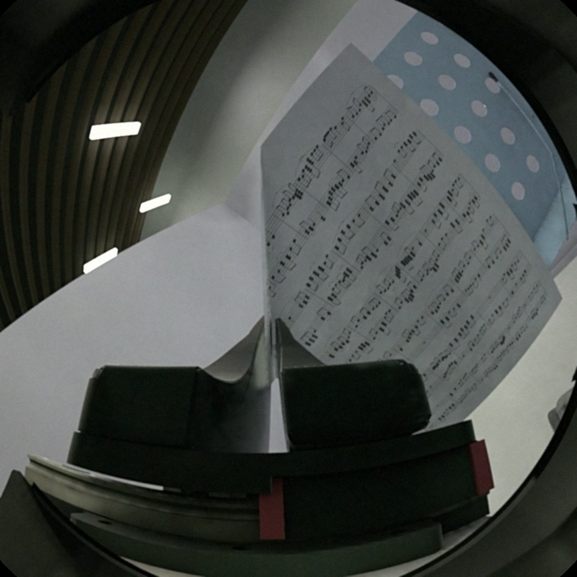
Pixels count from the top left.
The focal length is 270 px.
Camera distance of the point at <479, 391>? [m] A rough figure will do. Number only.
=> 0.21
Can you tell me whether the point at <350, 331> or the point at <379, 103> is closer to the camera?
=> point at <379, 103>
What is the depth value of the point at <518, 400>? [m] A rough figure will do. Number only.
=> 0.46
